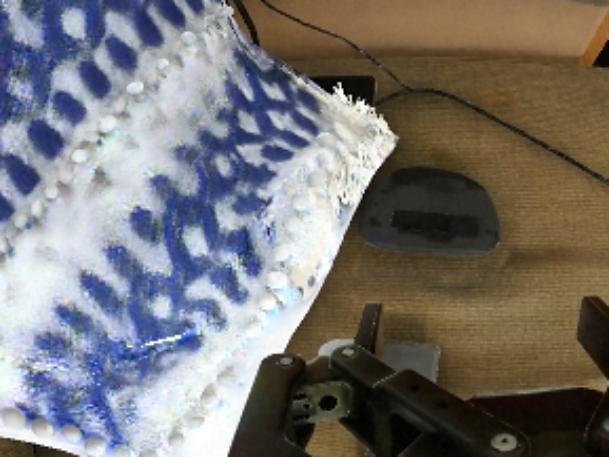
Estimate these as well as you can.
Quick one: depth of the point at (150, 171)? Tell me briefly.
7.7 inches.
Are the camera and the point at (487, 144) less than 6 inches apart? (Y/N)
N.
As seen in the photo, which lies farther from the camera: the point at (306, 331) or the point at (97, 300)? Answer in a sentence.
The point at (306, 331) is deeper.
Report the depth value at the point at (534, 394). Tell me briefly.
About 3.2 inches from the camera.
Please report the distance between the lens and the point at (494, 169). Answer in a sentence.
It's about 11.8 inches away.
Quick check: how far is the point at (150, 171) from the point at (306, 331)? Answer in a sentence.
I get 6.9 inches.
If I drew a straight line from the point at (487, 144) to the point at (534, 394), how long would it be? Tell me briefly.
Looks like 11.0 inches.
